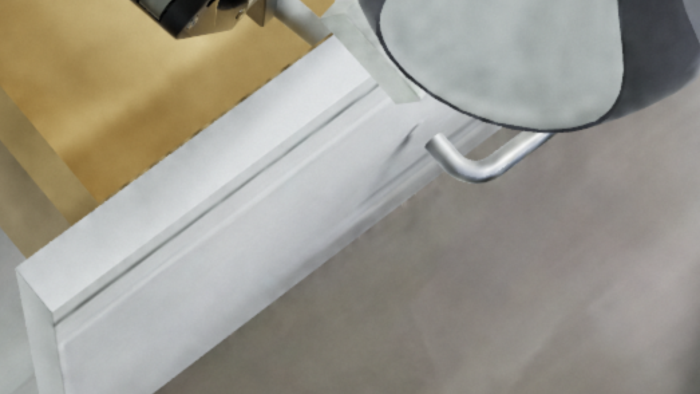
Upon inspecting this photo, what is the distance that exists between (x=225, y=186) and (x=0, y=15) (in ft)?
0.652

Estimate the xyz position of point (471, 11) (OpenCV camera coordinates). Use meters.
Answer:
(0.030, -0.046, 0.664)

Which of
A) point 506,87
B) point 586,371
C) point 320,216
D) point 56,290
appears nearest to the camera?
point 506,87

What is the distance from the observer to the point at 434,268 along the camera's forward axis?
1.742 meters

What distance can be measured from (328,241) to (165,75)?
90 millimetres

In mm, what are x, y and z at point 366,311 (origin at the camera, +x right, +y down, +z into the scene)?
(10, 74, 1730)

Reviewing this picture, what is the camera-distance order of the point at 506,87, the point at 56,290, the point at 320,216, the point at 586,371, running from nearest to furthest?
1. the point at 506,87
2. the point at 56,290
3. the point at 320,216
4. the point at 586,371

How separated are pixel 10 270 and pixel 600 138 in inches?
23.17

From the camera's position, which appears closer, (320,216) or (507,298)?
(320,216)

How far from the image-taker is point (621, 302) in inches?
68.56

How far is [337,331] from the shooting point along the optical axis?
67.88 inches

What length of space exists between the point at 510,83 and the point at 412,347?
1050 millimetres

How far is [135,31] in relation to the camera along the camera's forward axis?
1.043m

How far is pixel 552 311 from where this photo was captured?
1.737 metres

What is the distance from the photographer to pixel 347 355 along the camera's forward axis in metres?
1.719

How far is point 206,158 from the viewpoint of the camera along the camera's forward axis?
881 mm

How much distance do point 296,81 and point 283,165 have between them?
0.032m

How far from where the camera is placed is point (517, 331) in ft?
5.678

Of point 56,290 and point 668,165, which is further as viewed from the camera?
point 668,165

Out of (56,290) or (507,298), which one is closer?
(56,290)

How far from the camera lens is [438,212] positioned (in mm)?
1756

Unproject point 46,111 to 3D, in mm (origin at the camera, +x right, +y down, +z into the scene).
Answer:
(-116, -32, 1030)

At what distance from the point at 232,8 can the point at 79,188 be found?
3.21 inches
